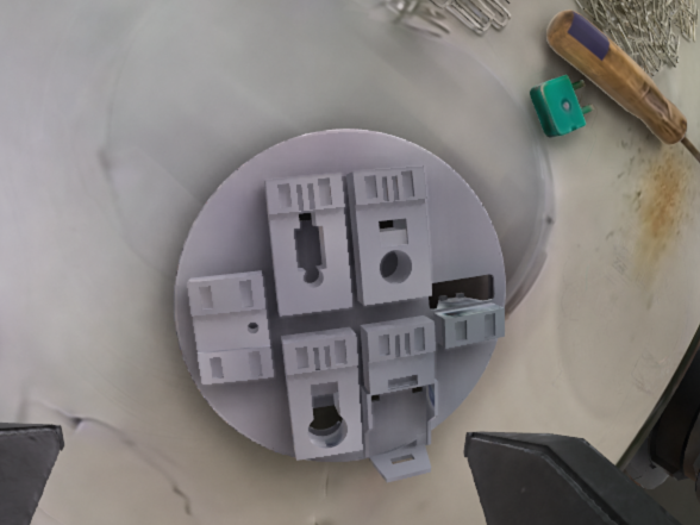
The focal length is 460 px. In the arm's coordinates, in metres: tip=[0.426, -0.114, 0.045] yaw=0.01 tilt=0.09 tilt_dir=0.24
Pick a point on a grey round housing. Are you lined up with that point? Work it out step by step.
Grey round housing: pixel (242, 302)
Spot straight below the gripper: (254, 369)
Offset right in the picture: about -0.003 m
Offset up in the picture: about 0.022 m
Picture right, in the arm's axes = (cos(yaw), sin(yaw)) = (cos(0.01), sin(0.01)) = (1.000, 0.010)
Picture up, in the arm's axes = (-sin(yaw), cos(yaw)) = (-0.010, 1.000)
Move = offset right * picture right + offset up * picture up = -0.003 * (1.000, 0.010) + 0.022 * (-0.010, 1.000) = (-0.003, 0.022) m
New position = tip + move = (0.426, -0.114) + (-0.003, 0.022) = (0.423, -0.092) m
Length of the move = sqrt((-0.003)^2 + 0.022^2) = 0.022 m
Lined up (within 0.02 m)? 0.022 >= 0.02, so no
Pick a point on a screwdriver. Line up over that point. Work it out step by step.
Screwdriver: pixel (581, 47)
Spot straight below the gripper: (254, 369)
Offset right in the picture: about 0.118 m
Offset up in the picture: about 0.109 m
Picture right, in the arm's axes = (cos(yaw), sin(yaw)) = (cos(0.01), sin(0.01)) = (1.000, 0.010)
Picture up, in the arm's axes = (-sin(yaw), cos(yaw)) = (-0.010, 1.000)
Move = offset right * picture right + offset up * picture up = 0.118 * (1.000, 0.010) + 0.109 * (-0.010, 1.000) = (0.117, 0.110) m
New position = tip + move = (0.426, -0.114) + (0.117, 0.110) = (0.543, -0.004) m
Length of the move = sqrt(0.117^2 + 0.110^2) = 0.161 m
Already lined up (within 0.02 m)? 0.161 >= 0.02, so no
